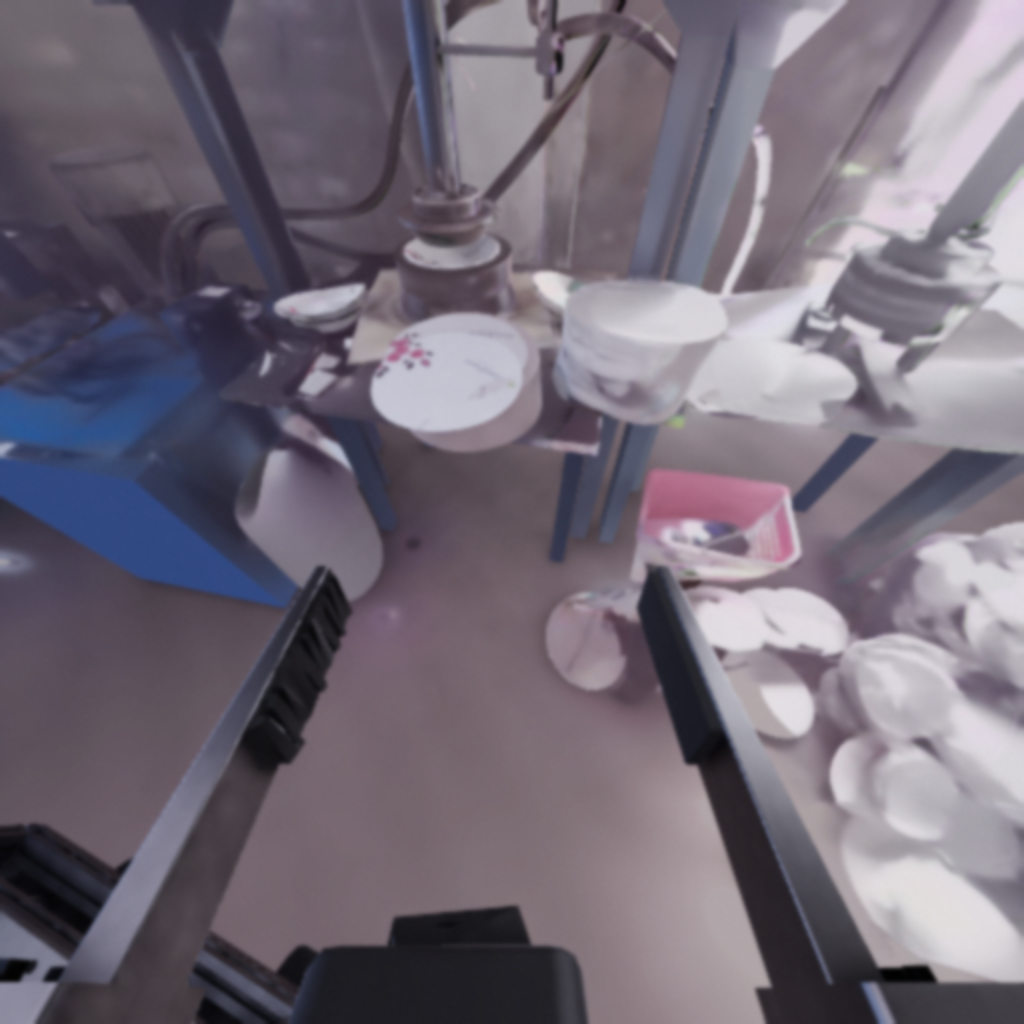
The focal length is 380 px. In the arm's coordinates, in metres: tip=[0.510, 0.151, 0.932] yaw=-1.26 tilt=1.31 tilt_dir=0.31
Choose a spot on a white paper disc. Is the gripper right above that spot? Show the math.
White paper disc: at (453, 369)
Going straight down, the gripper lands at: (510, 766)
Gap right in the picture ≈ -0.071 m
Gap up in the picture ≈ 0.400 m
Picture right, in the arm's axes = (cos(yaw), sin(yaw)) = (cos(-1.26), sin(-1.26)) = (0.306, -0.952)
Picture up, in the arm's axes = (-sin(yaw), cos(yaw)) = (0.952, 0.306)
Move = gap right * picture right + gap up * picture up = -0.071 * (0.306, -0.952) + 0.400 * (0.952, 0.306) = (0.359, 0.190) m
Target = tip + move = (0.510, 0.151) + (0.359, 0.190) = (0.869, 0.341) m
Length of the move = sqrt(0.359^2 + 0.190^2) = 0.406 m
Lined up (within 0.02 m)? 0.406 >= 0.02, so no
